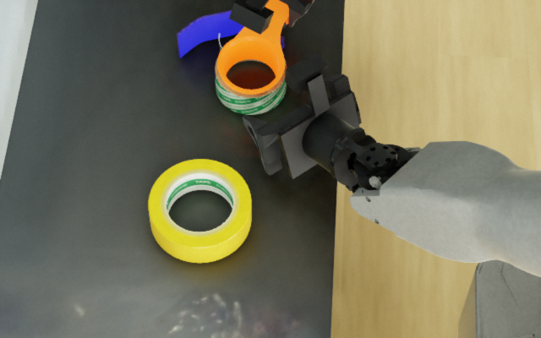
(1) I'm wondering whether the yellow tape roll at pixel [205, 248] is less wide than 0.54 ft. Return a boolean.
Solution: true
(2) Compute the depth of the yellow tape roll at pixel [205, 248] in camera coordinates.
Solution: As far as I can tell, the yellow tape roll at pixel [205, 248] is 4.5 ft from the camera.
